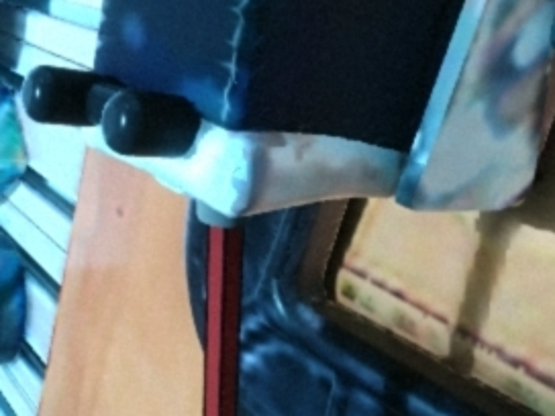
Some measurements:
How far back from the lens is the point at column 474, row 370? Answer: Somewhere near 16 cm.
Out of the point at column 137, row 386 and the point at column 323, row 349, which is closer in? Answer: The point at column 323, row 349 is closer.
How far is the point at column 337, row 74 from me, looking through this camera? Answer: The depth is 11 cm.
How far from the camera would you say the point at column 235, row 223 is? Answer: It's about 11 cm away.
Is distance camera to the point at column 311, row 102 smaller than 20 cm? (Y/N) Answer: Y
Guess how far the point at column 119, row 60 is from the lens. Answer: I'd say 11 cm.
